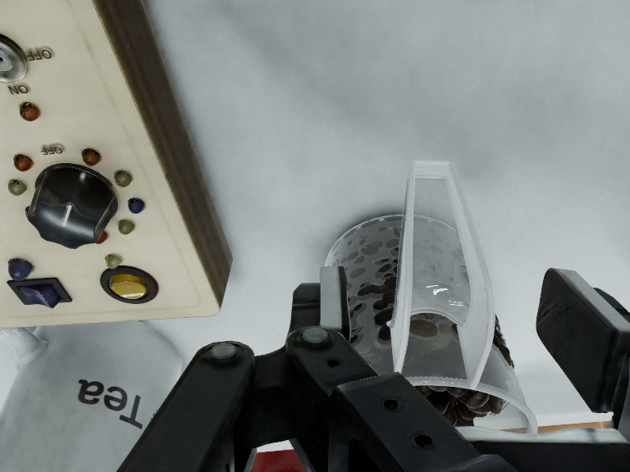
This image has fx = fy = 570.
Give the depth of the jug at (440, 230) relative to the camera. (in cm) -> 18.3 centimetres
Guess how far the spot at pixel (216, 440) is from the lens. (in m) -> 0.091 metres
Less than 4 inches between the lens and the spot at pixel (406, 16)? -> no
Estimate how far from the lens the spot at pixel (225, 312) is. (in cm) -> 29.5 centimetres
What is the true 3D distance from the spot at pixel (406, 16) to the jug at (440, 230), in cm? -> 6.8 centimetres
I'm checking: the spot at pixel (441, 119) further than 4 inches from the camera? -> yes
